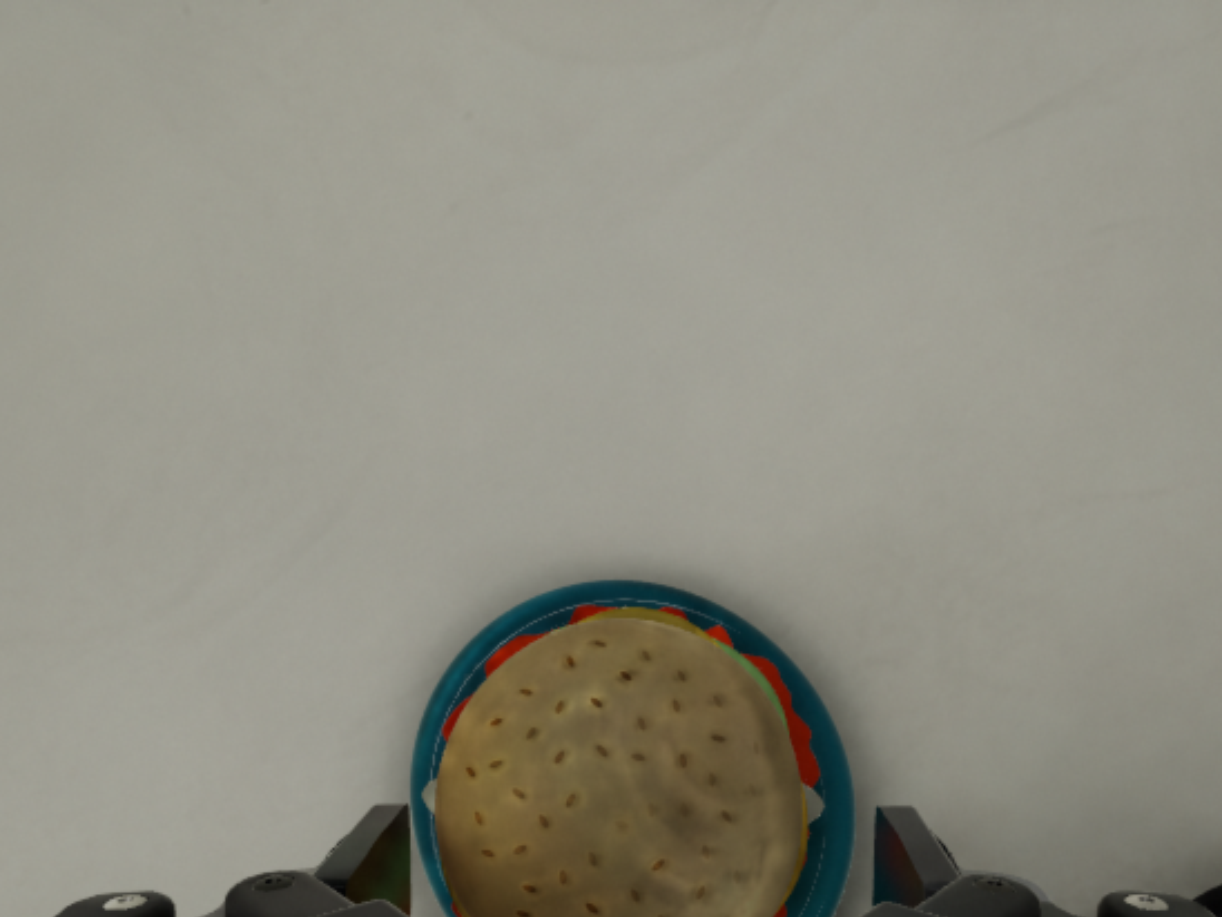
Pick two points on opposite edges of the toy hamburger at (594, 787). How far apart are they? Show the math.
True size: about 6.9 cm
Endpoints: (428, 784), (813, 791)
Size in pixels = sqrt((813 - 428)^2 + (791 - 784)^2) = 385 px
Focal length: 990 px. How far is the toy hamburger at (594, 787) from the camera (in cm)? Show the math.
Depth = focal length * true size / size in pixels = 990 * 6.9 / 385 = 17.7 cm
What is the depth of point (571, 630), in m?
0.179
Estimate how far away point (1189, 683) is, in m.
0.237
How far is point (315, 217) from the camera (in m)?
0.259
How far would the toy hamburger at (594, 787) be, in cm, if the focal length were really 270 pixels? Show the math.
Depth = focal length * true size / size in pixels = 270 * 6.9 / 385 = 4.8 cm
